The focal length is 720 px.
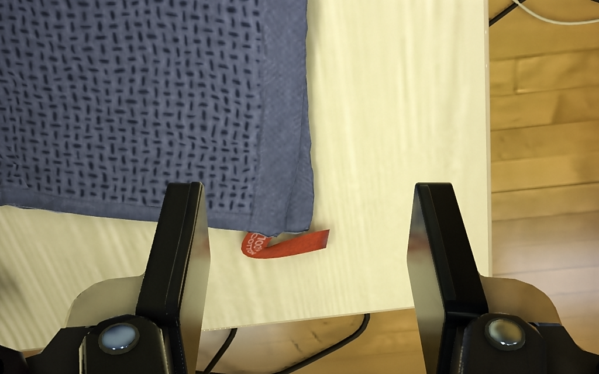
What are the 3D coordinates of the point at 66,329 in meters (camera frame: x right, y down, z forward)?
(-0.036, 0.022, 0.111)

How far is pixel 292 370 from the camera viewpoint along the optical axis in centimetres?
136.2

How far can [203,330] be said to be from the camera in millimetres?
335

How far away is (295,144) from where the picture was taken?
0.274 m

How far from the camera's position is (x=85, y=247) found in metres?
0.309

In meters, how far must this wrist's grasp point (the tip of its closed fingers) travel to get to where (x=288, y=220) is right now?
0.147

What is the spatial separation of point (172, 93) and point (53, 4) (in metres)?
0.050

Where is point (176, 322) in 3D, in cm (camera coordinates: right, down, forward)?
(-1.9, 2.1, 11.1)

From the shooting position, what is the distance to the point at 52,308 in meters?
0.328

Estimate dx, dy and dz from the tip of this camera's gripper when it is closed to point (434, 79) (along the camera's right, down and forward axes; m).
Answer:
(0.048, -0.045, 0.116)

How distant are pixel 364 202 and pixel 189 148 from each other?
75mm

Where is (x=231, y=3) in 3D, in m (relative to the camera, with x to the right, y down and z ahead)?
(-0.022, -0.061, 0.238)

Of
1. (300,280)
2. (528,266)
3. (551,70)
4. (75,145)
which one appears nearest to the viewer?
(75,145)

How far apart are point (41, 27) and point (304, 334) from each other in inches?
44.64

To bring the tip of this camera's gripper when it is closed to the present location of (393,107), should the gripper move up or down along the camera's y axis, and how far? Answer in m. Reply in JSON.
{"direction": "up", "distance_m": 0.035}

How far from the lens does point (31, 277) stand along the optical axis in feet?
1.043

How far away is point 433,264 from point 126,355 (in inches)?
2.06

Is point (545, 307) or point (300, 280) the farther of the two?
point (300, 280)

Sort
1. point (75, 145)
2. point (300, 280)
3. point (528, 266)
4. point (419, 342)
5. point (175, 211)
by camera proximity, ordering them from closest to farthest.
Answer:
point (175, 211) < point (75, 145) < point (300, 280) < point (528, 266) < point (419, 342)

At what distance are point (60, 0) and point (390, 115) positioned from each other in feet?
0.406

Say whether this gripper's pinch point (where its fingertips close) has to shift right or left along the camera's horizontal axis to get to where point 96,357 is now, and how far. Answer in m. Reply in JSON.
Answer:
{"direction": "left", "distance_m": 0.030}

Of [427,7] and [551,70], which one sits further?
[551,70]

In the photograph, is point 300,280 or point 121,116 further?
point 300,280

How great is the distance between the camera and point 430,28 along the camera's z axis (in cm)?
25.4

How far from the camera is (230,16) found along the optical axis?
241 millimetres

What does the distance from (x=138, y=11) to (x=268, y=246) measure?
0.115 meters

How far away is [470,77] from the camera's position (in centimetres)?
26.4
